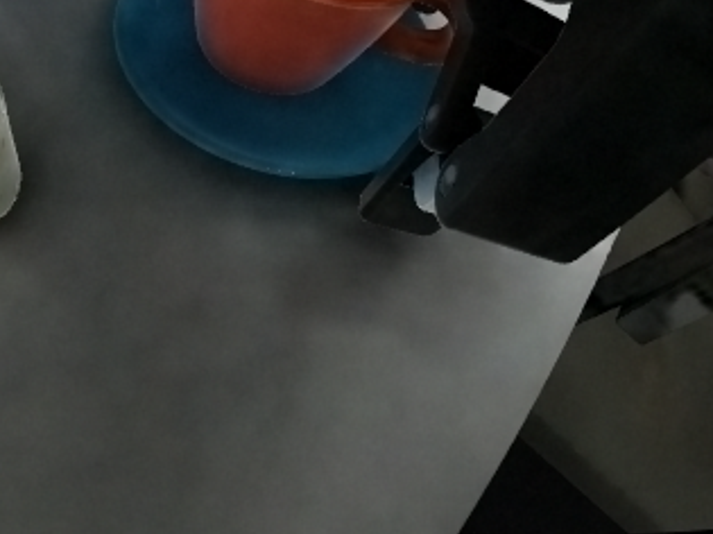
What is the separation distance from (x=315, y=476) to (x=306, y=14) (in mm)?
100

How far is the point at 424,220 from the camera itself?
0.14 meters

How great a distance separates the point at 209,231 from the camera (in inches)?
5.19

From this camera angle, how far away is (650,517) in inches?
41.60

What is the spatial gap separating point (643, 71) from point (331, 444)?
0.10 meters

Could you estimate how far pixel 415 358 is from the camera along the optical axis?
0.14 metres

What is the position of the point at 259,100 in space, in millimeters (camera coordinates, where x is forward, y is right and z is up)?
(145, -26, 44)

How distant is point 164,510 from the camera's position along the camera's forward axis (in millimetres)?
104

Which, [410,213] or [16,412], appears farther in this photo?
[410,213]

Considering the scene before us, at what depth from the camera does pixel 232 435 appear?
0.381 feet

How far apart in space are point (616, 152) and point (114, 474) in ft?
0.35

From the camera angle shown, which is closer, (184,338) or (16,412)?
(16,412)

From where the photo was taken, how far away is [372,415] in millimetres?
130

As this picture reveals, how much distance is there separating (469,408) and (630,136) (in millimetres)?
91

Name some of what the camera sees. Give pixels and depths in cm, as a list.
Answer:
- orange cup [288,32]: 11.7 cm

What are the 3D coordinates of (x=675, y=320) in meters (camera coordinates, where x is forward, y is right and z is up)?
(0.245, 0.156, -0.026)

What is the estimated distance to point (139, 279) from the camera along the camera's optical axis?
0.397ft

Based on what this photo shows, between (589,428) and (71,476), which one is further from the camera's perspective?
(589,428)
